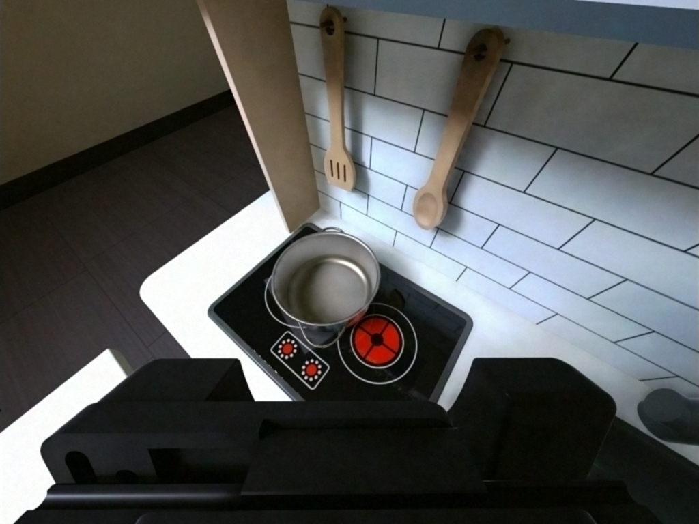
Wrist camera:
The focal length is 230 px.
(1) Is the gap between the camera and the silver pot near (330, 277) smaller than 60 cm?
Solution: Yes.
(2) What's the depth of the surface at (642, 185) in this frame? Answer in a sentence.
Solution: Relative to the camera, the surface at (642, 185) sits at a depth of 14.0 cm.
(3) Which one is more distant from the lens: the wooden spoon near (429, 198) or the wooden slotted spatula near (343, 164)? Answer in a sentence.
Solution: Measured from the camera, the farther of the wooden spoon near (429, 198) and the wooden slotted spatula near (343, 164) is the wooden slotted spatula.
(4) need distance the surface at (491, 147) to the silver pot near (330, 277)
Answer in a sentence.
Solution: The distance from the surface at (491, 147) to the silver pot near (330, 277) is 21.9 cm.
